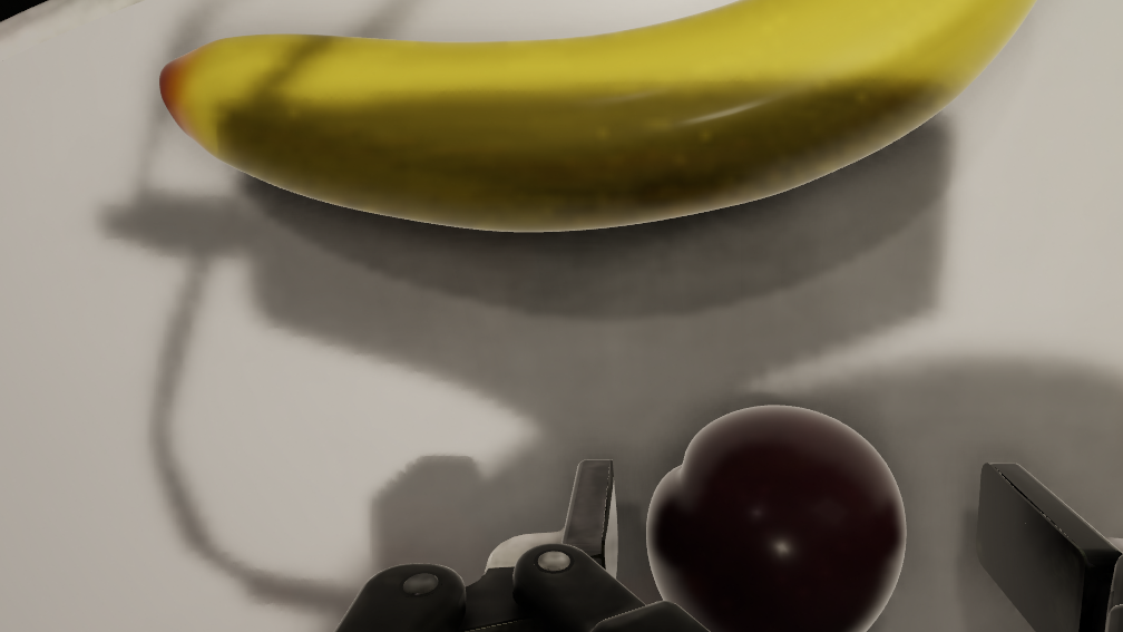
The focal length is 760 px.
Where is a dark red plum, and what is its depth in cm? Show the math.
Pixel: (730, 519)
Edge pixels: (684, 459), (883, 608)
Apparent size = sqrt((883 - 684)^2 + (608 - 459)^2) = 249 px
Real size: about 4.3 cm
Distance = focal length * real size / apparent size = 760 * 4.3 / 249 = 13.1 cm
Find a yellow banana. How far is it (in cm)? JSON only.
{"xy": [513, 129], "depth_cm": 13.1}
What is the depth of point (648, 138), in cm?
12.9
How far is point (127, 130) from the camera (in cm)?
16.7
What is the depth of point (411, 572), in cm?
10.9
